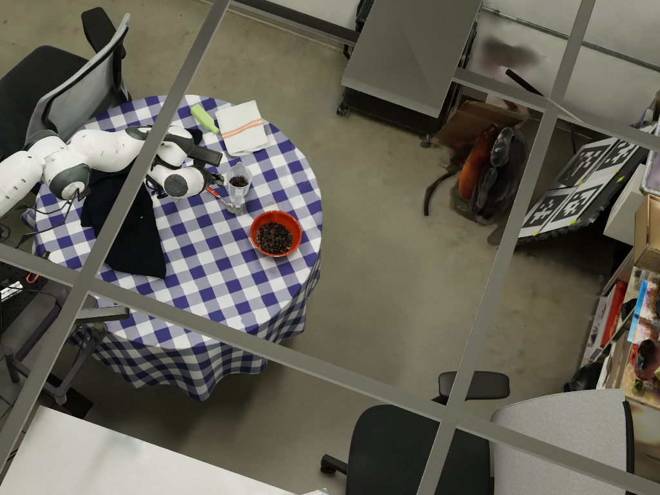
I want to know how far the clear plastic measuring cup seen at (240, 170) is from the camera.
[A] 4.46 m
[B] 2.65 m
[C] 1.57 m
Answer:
A
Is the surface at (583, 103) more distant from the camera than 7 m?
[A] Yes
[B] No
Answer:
B
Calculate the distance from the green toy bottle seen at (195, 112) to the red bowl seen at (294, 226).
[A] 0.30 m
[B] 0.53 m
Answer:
B
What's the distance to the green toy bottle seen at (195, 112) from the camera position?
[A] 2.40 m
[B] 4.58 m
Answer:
B
